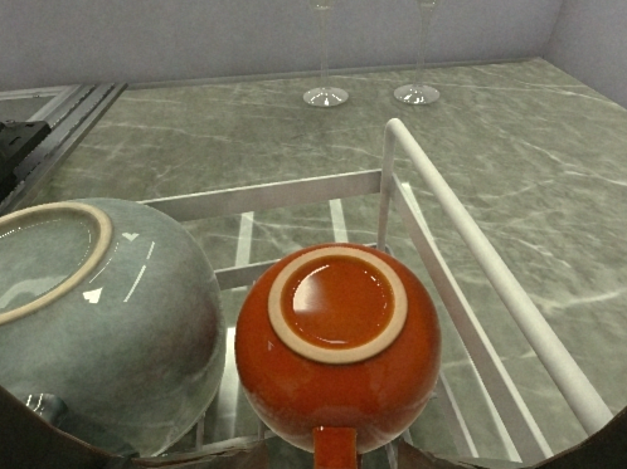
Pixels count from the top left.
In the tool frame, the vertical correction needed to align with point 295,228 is 1.2 centimetres up.
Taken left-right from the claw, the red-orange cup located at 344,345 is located 0.4 centimetres to the right.
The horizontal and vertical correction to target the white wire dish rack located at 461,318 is 4.4 centimetres to the right and 2.0 centimetres up.
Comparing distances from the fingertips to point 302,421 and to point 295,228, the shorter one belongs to point 302,421.
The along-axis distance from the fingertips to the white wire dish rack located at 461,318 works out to 2.7 centimetres.
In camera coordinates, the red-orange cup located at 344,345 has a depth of 11.4 centimetres.
